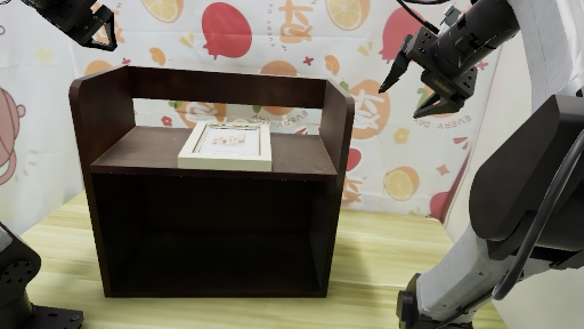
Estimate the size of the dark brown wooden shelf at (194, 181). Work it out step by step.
Real span: about 40.4 cm
Opposite edges: (83, 181), (344, 181)
Span in the image = 344 - 83 = 261 px
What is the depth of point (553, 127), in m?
0.20
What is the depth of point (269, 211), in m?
0.78
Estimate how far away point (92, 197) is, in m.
0.52
